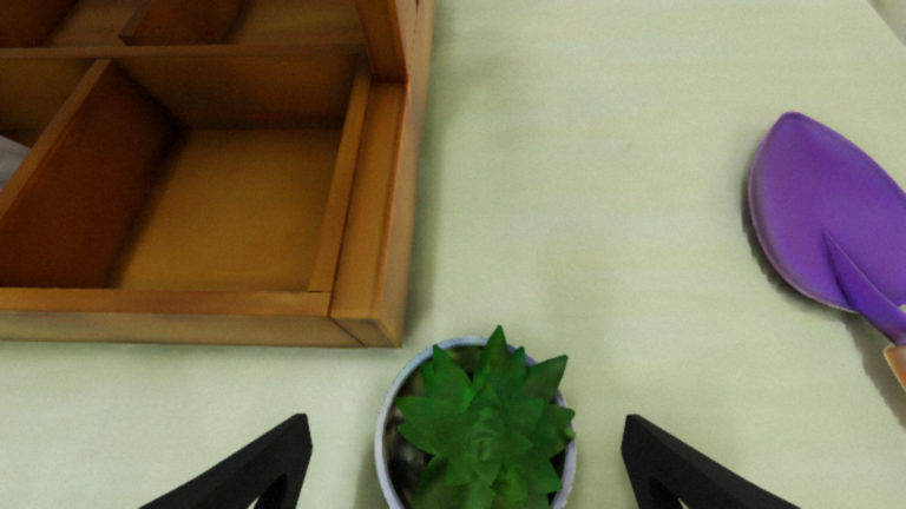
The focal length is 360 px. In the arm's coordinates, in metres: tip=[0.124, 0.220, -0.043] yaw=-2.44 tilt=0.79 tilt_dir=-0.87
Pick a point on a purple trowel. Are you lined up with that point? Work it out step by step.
Purple trowel: pixel (813, 235)
Where the gripper would land if lowered vertically: (465, 431)
Gap right in the picture ≈ 0.165 m
Gap up in the picture ≈ 0.083 m
Picture right, in the arm's axes = (cos(yaw), sin(yaw)) = (cos(-2.44), sin(-2.44)) = (-0.764, -0.645)
Picture up, in the arm's axes = (-sin(yaw), cos(yaw)) = (0.645, -0.764)
Move = gap right × picture right + gap up × picture up = 0.165 × (-0.764, -0.645) + 0.083 × (0.645, -0.764) = (-0.073, -0.170) m
New position = tip + move = (0.124, 0.220) + (-0.073, -0.170) = (0.051, 0.050) m
Length of the move = √((-0.073)² + (-0.170)²) = 0.185 m
Lined up (within 0.02 m)? 0.185 ≥ 0.02, so no
